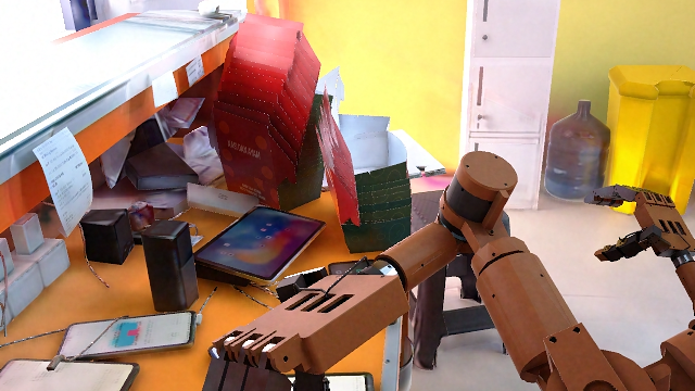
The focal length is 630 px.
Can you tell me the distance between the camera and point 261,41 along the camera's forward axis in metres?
1.204

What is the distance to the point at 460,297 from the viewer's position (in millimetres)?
2436

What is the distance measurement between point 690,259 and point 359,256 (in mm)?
817

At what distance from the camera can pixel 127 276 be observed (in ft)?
3.399

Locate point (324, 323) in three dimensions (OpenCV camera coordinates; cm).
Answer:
(-2.0, 11.2, 55.2)

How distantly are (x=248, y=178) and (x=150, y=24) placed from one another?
0.401 m

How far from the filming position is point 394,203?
1.053 meters

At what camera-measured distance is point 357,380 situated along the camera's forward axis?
0.779m

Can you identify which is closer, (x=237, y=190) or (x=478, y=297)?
(x=237, y=190)

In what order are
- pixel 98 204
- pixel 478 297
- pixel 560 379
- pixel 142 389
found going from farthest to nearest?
pixel 478 297
pixel 98 204
pixel 142 389
pixel 560 379

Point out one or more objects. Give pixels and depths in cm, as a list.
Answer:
- phone [161, 327]: 89.0 cm
- box [389, 167]: 102.8 cm
- black adapter [103, 241]: 105.6 cm
- tablet [230, 262]: 97.9 cm
- black power bank [169, 266]: 90.1 cm

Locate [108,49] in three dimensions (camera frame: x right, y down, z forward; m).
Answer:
(-0.417, -0.254, 1.095)

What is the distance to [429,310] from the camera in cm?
200.5

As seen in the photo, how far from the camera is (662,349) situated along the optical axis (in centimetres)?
51.2

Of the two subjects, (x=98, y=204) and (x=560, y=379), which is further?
(x=98, y=204)

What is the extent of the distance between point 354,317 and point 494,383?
158.8cm

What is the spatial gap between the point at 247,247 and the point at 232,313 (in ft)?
0.430

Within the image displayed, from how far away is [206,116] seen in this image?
1.624 m
